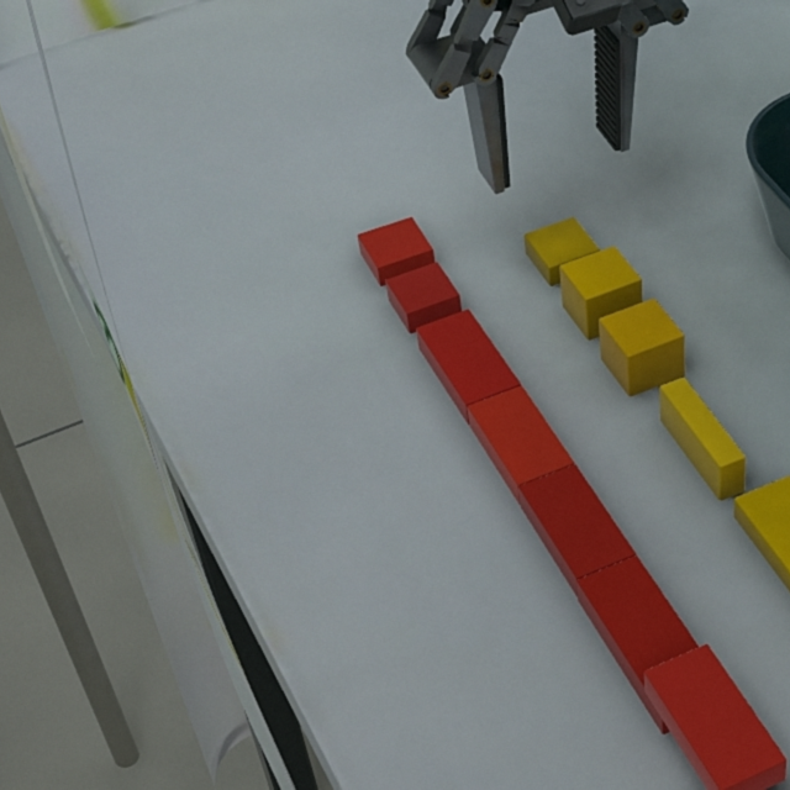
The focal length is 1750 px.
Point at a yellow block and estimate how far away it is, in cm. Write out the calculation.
Position in the image: (681, 396)
Endpoints: (663, 385), (742, 492)
Span in the image = √((742 − 663)² + (492 − 385)²) = 133 px
Physical span ≈ 5.9 cm
Depth = focal length × physical span ÷ span in the image = 1750 × 5.9 ÷ 133 = 77.6 cm
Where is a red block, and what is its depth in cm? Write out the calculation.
Position in the image: (463, 373)
Endpoints: (438, 378), (491, 341)
Span in the image = √((491 − 438)² + (378 − 341)²) = 65 px
Physical span ≈ 3.0 cm
Depth = focal length × physical span ÷ span in the image = 1750 × 3.0 ÷ 65 = 80.8 cm
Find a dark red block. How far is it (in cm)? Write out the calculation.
Position in the image: (578, 515)
Endpoints: (544, 544), (603, 504)
Span in the image = √((603 − 544)² + (544 − 504)²) = 71 px
Physical span ≈ 3.0 cm
Depth = focal length × physical span ÷ span in the image = 1750 × 3.0 ÷ 71 = 73.9 cm
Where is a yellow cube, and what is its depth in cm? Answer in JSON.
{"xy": [644, 333], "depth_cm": 78.6}
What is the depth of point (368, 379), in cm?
81.2
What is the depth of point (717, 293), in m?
0.843
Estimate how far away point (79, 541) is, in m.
1.739
